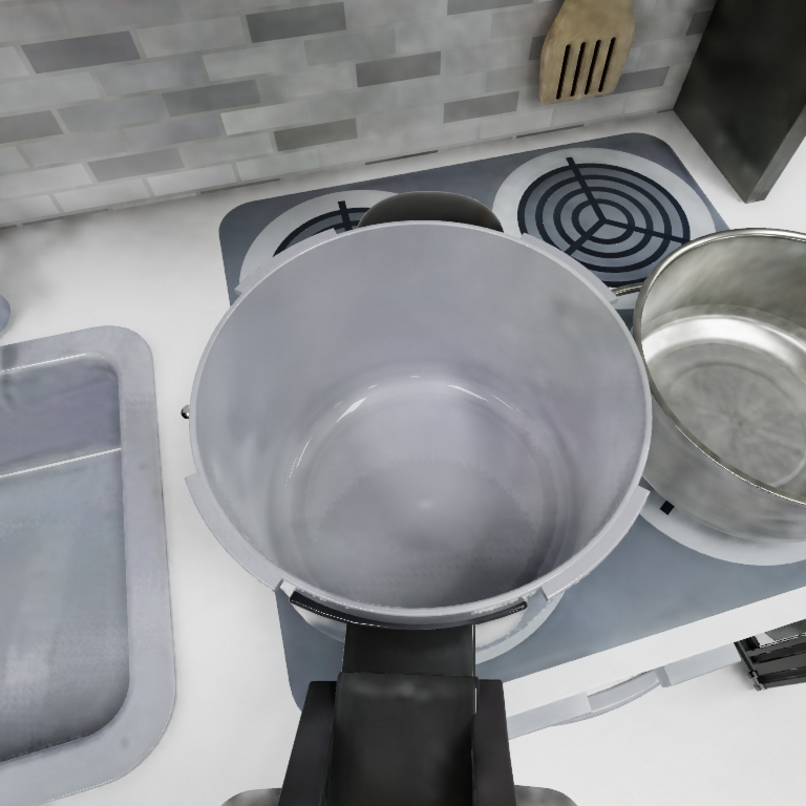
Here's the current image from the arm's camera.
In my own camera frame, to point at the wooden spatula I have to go up.
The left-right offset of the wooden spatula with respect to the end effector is 0.077 meters right.
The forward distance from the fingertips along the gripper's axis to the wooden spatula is 0.218 meters.
